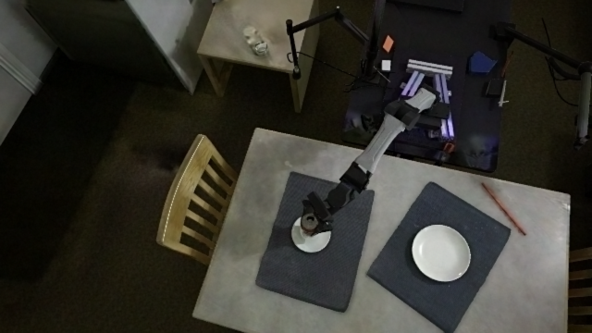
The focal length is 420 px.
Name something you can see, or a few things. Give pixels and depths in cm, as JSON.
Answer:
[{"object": "large white plate", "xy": [433, 248], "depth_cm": 146.4}, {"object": "chair", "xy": [171, 208], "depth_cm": 144.0}, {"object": "small blue block", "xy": [480, 60], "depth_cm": 176.6}, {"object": "dark blue cloth placemat", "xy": [442, 308], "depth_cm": 139.0}]

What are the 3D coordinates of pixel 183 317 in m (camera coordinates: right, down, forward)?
(-0.575, 0.774, 2.143)

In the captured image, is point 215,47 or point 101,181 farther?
point 101,181

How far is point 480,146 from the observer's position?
163.7 centimetres

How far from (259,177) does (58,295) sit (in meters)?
1.42

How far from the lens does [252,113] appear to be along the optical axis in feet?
8.52

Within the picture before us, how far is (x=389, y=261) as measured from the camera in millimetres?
1459

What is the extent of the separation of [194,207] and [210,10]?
1.28 m

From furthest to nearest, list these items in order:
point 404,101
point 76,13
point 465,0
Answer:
point 76,13, point 465,0, point 404,101

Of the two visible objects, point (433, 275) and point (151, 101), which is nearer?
point (433, 275)

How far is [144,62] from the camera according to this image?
239.9cm

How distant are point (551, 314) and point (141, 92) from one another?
245.8 centimetres

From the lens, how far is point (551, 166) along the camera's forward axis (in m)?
2.36

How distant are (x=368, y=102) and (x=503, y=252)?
0.76 m

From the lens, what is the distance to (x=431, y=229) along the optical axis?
1480 millimetres

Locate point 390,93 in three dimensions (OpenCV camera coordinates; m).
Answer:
(0.393, -0.301, 1.736)

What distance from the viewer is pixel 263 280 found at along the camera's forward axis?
1.46 meters

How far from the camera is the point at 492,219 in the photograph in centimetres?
149.7
